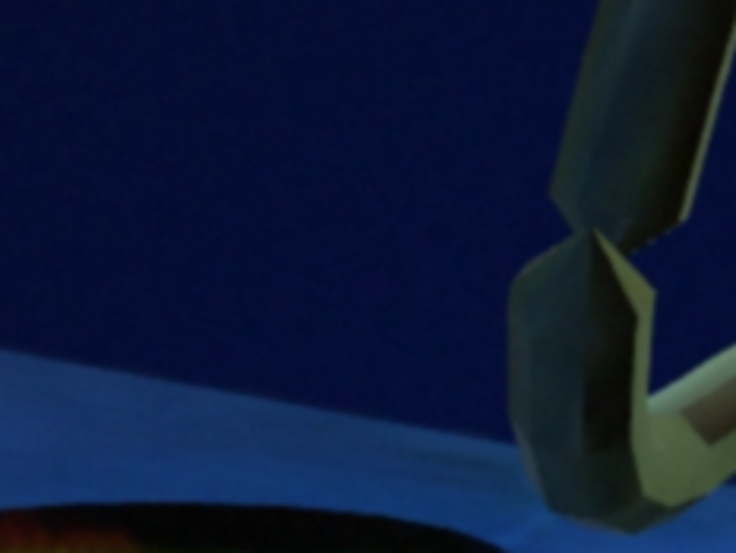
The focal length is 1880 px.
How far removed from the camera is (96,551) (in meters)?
0.08

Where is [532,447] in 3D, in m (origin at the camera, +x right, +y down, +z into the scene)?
(0.004, 0.004, 0.049)

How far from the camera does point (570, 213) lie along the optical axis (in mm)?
48

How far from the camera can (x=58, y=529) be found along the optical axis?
3.08 inches

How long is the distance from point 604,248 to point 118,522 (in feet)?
0.12

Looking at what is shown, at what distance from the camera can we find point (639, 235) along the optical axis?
0.156 feet

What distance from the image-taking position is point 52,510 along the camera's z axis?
0.258 ft

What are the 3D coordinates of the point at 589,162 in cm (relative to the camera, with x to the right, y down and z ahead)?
(0.5, -0.3, 4.7)

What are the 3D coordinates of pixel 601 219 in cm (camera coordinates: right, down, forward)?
(0.6, -0.1, 4.7)

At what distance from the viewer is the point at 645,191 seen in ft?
0.15

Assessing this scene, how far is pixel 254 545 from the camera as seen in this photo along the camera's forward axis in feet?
0.25

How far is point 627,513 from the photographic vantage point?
0.171 feet

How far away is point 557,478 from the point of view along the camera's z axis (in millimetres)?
50
